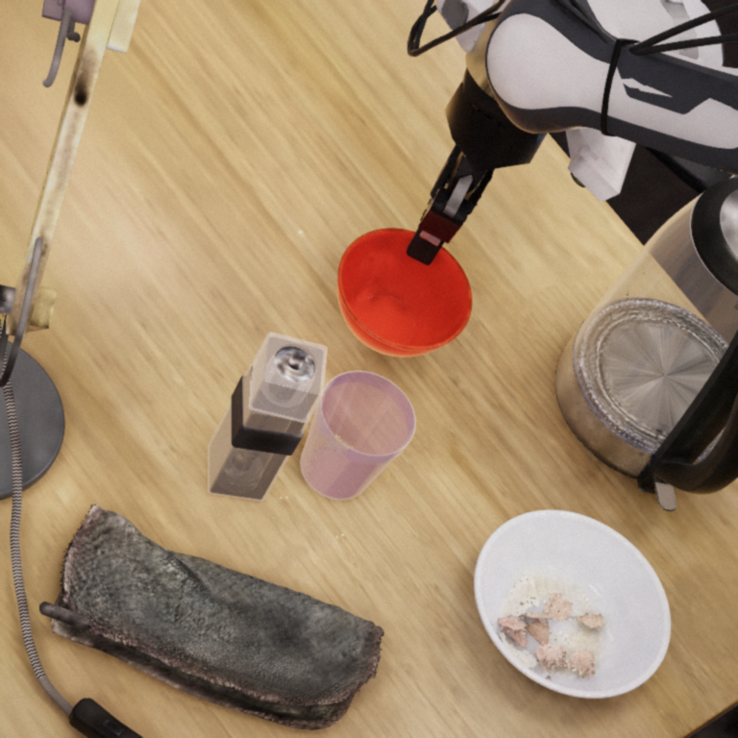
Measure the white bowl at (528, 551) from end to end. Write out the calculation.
Actual size ≈ 15.7 cm
Edge pixels: (496, 528), (647, 679)
Apparent size = √((647 - 496)² + (679 - 528)²) = 214 px
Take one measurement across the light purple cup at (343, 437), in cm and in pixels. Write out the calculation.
Actual size ≈ 10.0 cm
Edge pixels: (304, 477), (396, 385)
Apparent size = √((396 - 304)² + (477 - 385)²) = 130 px
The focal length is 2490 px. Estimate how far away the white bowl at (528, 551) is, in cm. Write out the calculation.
Depth = focal length × actual size / apparent size = 2490 × 15.7 / 214 = 182.7 cm
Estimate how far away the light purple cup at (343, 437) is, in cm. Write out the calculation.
Depth = focal length × actual size / apparent size = 2490 × 10.0 / 130 = 191.5 cm
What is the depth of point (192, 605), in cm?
176.6
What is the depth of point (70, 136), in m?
1.542
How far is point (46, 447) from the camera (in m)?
1.822
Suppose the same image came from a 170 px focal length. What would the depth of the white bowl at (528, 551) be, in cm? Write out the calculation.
Depth = focal length × actual size / apparent size = 170 × 15.7 / 214 = 12.5 cm
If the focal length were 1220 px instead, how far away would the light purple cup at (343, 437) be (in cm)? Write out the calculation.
Depth = focal length × actual size / apparent size = 1220 × 10.0 / 130 = 93.8 cm
